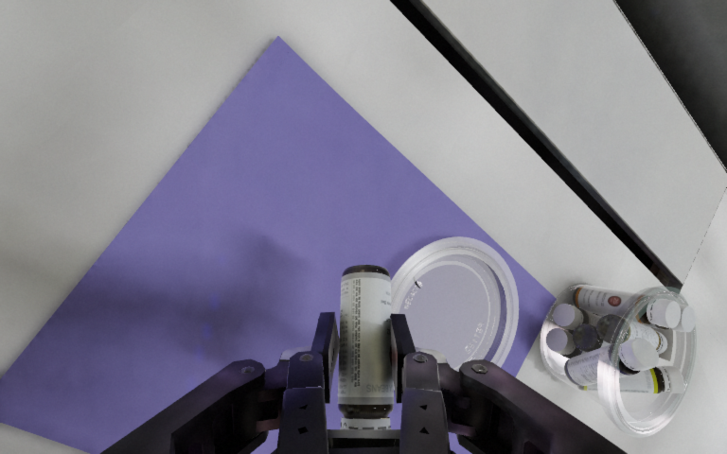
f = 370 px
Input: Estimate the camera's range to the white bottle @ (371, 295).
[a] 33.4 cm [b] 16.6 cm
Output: b
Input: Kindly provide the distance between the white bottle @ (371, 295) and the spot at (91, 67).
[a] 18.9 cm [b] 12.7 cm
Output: a
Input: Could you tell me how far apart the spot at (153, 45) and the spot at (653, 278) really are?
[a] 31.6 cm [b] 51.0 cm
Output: b
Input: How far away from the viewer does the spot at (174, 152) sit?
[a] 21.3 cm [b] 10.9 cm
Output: a
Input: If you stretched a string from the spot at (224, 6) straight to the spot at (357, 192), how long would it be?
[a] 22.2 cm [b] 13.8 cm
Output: b
